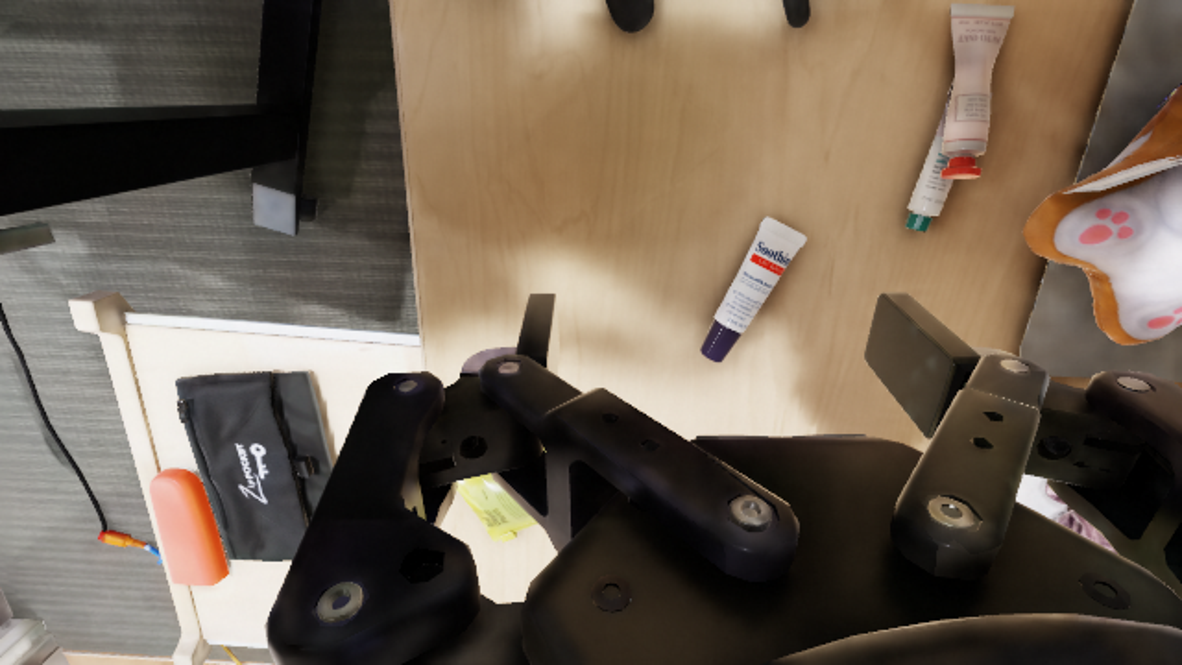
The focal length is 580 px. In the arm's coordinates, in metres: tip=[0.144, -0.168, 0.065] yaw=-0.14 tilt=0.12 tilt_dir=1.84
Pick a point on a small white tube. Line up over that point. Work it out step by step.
Small white tube: pixel (928, 204)
Going straight down, the gripper lands at: (668, 212)
Gap right in the picture ≈ 0.131 m
Gap up in the picture ≈ 0.007 m
Picture right, in the arm's axes = (cos(yaw), sin(yaw)) = (cos(-0.14), sin(-0.14)) = (0.990, -0.140)
Picture up, in the arm's axes = (-sin(yaw), cos(yaw)) = (0.140, 0.990)
Move = gap right × picture right + gap up × picture up = 0.131 × (0.990, -0.140) + 0.007 × (0.140, 0.990) = (0.131, -0.011) m
Goal = tip + move = (0.144, -0.168) + (0.131, -0.011) = (0.275, -0.179) m
Distance to move = √(0.131² + (-0.011)²) = 0.131 m
Lined up to begin with (within 0.02 m)? 0.131 ≥ 0.02, so no
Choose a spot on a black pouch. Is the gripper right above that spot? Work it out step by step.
Black pouch: pixel (268, 466)
Going straight down, the gripper lands at: (668, 212)
Gap right in the picture ≈ -0.307 m
Gap up in the picture ≈ -0.216 m
Picture right, in the arm's axes = (cos(yaw), sin(yaw)) = (cos(-0.14), sin(-0.14)) = (0.990, -0.140)
Picture up, in the arm's axes = (-sin(yaw), cos(yaw)) = (0.140, 0.990)
Move = gap right × picture right + gap up × picture up = -0.307 × (0.990, -0.140) + (-0.216) × (0.140, 0.990) = (-0.334, -0.171) m
Goal = tip + move = (0.144, -0.168) + (-0.334, -0.171) = (-0.190, -0.339) m
Distance to move = √((-0.334)² + (-0.171)²) = 0.375 m
Lined up (within 0.02 m)? 0.375 ≥ 0.02, so no
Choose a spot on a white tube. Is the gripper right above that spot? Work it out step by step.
White tube: pixel (783, 239)
Going straight down, the gripper lands at: (668, 212)
Gap right in the picture ≈ 0.063 m
Gap up in the picture ≈ -0.013 m
Picture right, in the arm's axes = (cos(yaw), sin(yaw)) = (cos(-0.14), sin(-0.14)) = (0.990, -0.140)
Picture up, in the arm's axes = (-sin(yaw), cos(yaw)) = (0.140, 0.990)
Move = gap right × picture right + gap up × picture up = 0.063 × (0.990, -0.140) + (-0.013) × (0.140, 0.990) = (0.061, -0.022) m
Goal = tip + move = (0.144, -0.168) + (0.061, -0.022) = (0.205, -0.190) m
Distance to move = √(0.061² + (-0.022)²) = 0.065 m
Lined up (within 0.02 m)? 0.065 ≥ 0.02, so no
